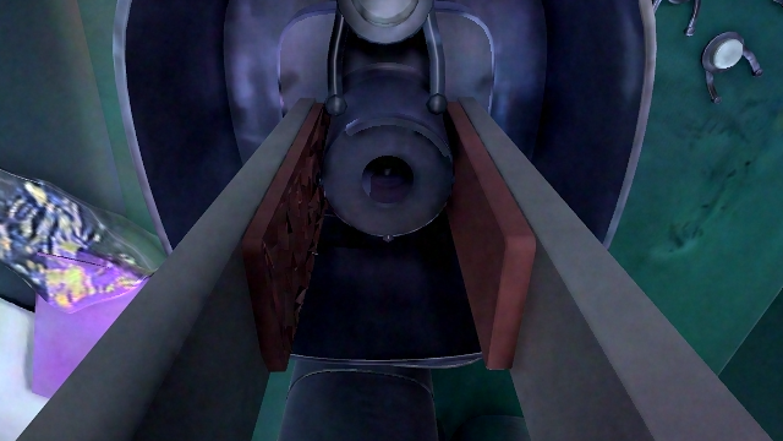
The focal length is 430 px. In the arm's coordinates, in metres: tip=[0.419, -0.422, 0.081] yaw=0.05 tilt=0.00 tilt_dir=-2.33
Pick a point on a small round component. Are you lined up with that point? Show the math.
Small round component: pixel (731, 43)
Going straight down, the gripper lands at: (386, 114)
Offset right in the picture ≈ 0.143 m
Offset up in the picture ≈ 0.006 m
Picture right, in the arm's axes = (cos(yaw), sin(yaw)) = (cos(0.05), sin(0.05)) = (0.999, 0.050)
Picture up, in the arm's axes = (-sin(yaw), cos(yaw)) = (-0.050, 0.999)
Move = offset right · picture right + offset up · picture up = 0.143 · (0.999, 0.050) + 0.006 · (-0.050, 0.999) = (0.143, 0.013) m
Goal = tip + move = (0.419, -0.422) + (0.143, 0.013) = (0.562, -0.409) m
Length of the move = √(0.143² + 0.013²) = 0.144 m
Lined up (within 0.02 m)? 0.144 ≥ 0.02, so no
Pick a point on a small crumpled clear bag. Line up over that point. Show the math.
Small crumpled clear bag: pixel (34, 207)
Going straight down, the gripper lands at: (386, 114)
Offset right in the picture ≈ -0.179 m
Offset up in the picture ≈ -0.069 m
Picture right, in the arm's axes = (cos(yaw), sin(yaw)) = (cos(0.05), sin(0.05)) = (0.999, 0.050)
Picture up, in the arm's axes = (-sin(yaw), cos(yaw)) = (-0.050, 0.999)
Move = offset right · picture right + offset up · picture up = -0.179 · (0.999, 0.050) + (-0.069) · (-0.050, 0.999) = (-0.175, -0.078) m
Goal = tip + move = (0.419, -0.422) + (-0.175, -0.078) = (0.244, -0.500) m
Length of the move = √((-0.175)² + (-0.078)²) = 0.192 m
Lined up before moving (within 0.02 m)? 0.192 ≥ 0.02, so no
